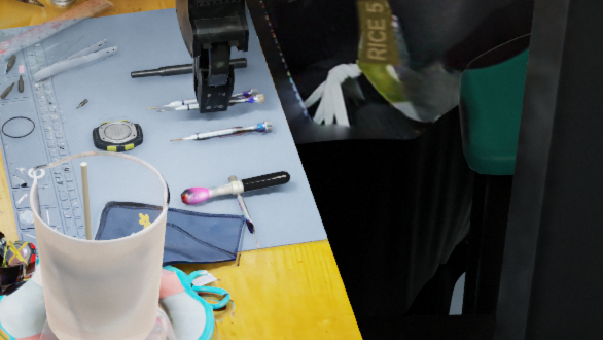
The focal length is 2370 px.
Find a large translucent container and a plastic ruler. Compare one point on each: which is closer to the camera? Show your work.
Large translucent container: pixel (116, 270), depth ~ 199.9 cm
Plastic ruler: pixel (87, 6), depth ~ 249.2 cm
Comparison: 199.9 < 249.2
Closer: large translucent container
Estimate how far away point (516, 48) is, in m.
2.977
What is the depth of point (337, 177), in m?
2.893
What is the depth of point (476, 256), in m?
3.122
